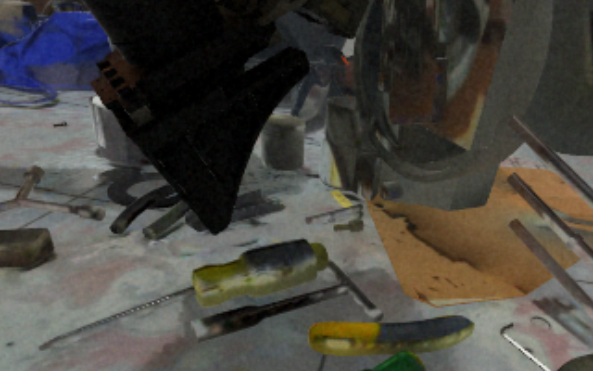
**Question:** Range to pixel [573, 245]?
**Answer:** Around 10.4 in.

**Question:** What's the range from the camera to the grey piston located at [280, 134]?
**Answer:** Around 22.0 in.

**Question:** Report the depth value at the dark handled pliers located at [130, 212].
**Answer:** Around 16.6 in.

